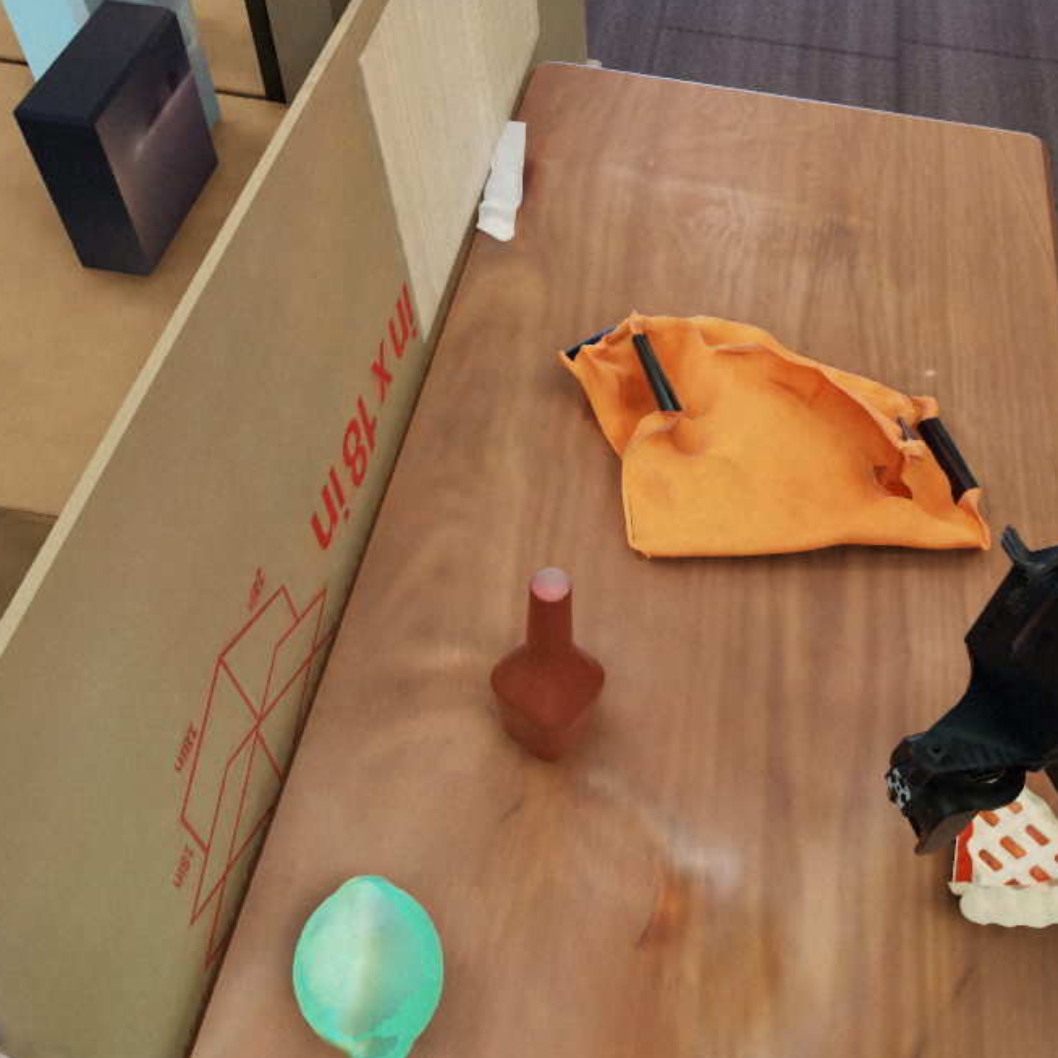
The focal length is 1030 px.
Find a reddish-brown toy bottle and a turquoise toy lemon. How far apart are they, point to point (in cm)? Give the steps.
Reddish-brown toy bottle: pixel (567, 675), depth ≈ 37.4 cm
Turquoise toy lemon: pixel (379, 995), depth ≈ 32.2 cm
Offset in the image plane ≈ 11.0 cm
Depth offset = 37.4 - 32.2 = 5.2 cm
Total distance = √(offset in the image plane² + depth offset²) = √(11.0² + 5.2²) = 12.2 cm
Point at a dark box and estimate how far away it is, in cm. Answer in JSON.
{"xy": [114, 101], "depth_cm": 37.3}
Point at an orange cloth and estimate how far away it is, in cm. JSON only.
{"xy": [715, 411], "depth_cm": 50.6}
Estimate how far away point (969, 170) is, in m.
0.651
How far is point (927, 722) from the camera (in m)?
0.435
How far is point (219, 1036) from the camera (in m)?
0.353
